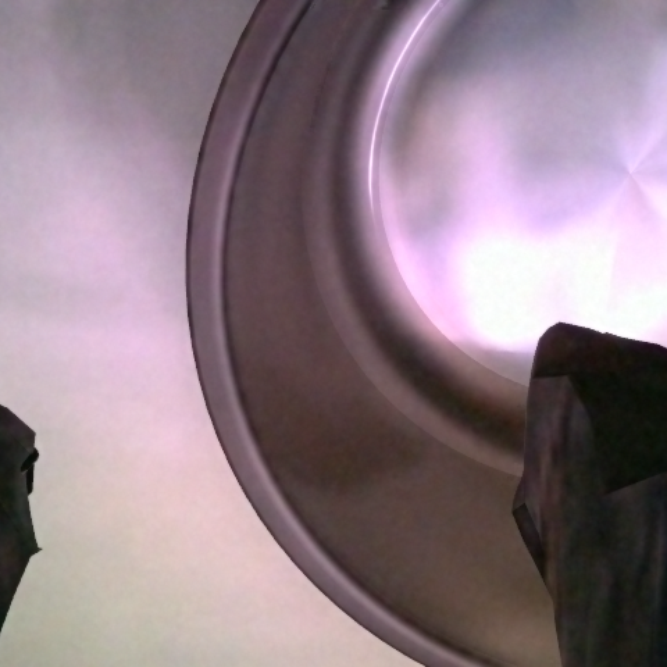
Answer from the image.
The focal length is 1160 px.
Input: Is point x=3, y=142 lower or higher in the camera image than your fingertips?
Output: higher
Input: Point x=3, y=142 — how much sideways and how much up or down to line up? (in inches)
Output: 1.8 inches left, then 0.0 inches up
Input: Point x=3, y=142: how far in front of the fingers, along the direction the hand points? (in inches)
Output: 3.7 inches
